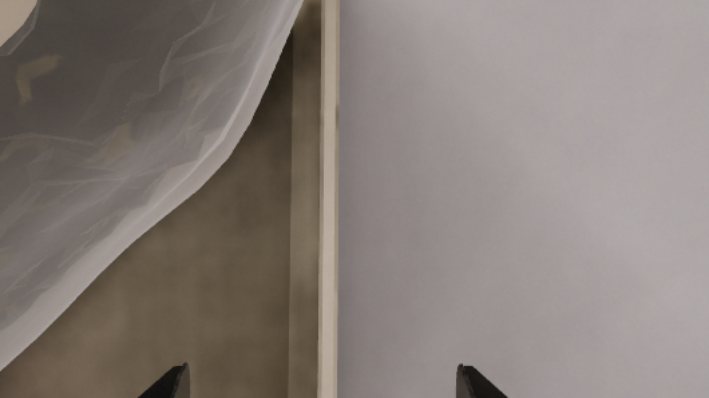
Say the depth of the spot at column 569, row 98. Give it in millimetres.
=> It's roughly 262 millimetres from the lens.
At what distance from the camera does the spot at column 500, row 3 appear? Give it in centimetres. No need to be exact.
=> Depth: 27 centimetres.
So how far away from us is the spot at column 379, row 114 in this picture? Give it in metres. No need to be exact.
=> It's about 0.26 metres away.
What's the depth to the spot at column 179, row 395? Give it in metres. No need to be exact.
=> I'd say 0.15 metres.
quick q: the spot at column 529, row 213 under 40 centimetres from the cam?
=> yes
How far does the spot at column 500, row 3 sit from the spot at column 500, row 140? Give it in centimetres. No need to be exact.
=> Close to 3 centimetres.
